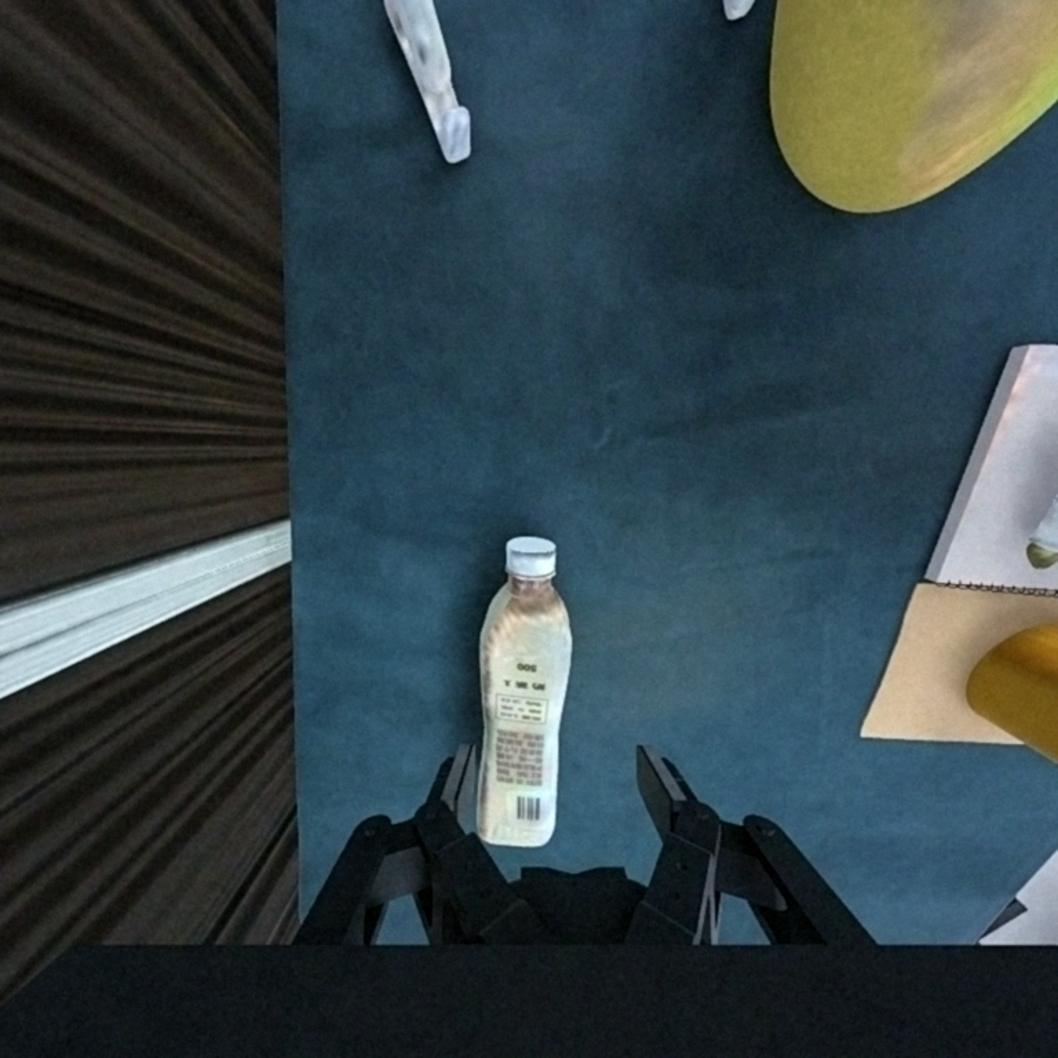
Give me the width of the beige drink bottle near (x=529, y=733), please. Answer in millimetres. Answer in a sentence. From the image, the width of the beige drink bottle near (x=529, y=733) is estimated at 50 mm.
